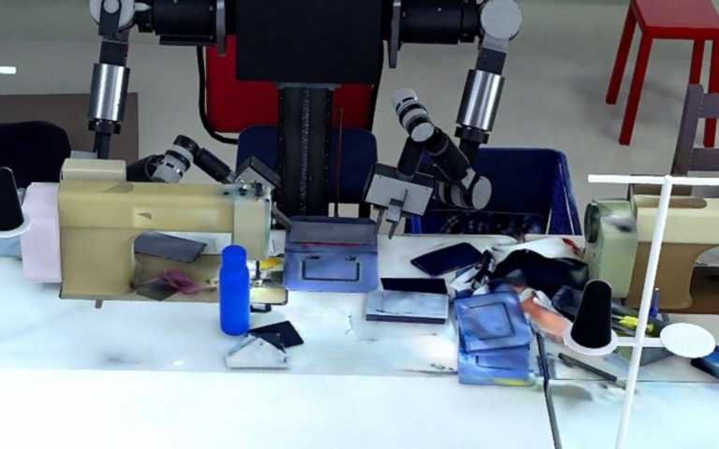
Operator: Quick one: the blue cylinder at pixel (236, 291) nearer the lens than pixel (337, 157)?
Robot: yep
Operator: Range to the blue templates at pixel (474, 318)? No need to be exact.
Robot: 3.2 m
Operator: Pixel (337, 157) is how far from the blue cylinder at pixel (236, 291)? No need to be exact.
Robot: 1.0 m
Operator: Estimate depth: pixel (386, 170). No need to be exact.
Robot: 3.2 m
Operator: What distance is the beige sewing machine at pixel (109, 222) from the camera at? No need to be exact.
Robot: 3.1 m
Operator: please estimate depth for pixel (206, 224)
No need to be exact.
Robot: 3.1 m
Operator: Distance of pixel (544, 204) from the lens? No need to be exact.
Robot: 4.2 m
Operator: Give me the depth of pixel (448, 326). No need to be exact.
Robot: 3.2 m
